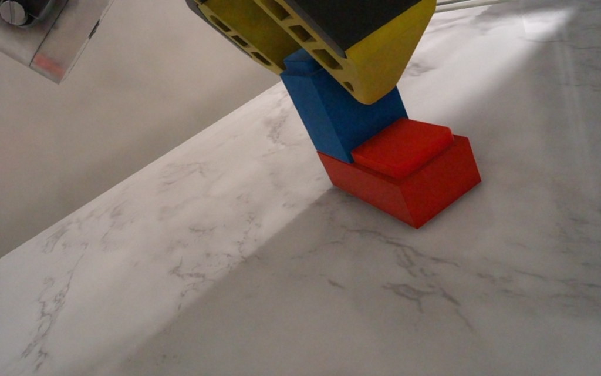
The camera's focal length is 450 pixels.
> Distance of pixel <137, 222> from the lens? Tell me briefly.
290 millimetres or so.
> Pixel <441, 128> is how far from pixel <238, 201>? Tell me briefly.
Roughly 123 millimetres in a straight line.
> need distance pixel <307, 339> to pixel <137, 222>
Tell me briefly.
I get 186 millimetres.
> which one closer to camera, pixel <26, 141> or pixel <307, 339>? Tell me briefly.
Pixel <307, 339>, by the look of it.
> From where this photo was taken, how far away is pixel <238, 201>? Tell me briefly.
Around 247 millimetres.
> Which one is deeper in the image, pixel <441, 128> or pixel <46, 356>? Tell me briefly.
The more distant is pixel <46, 356>.
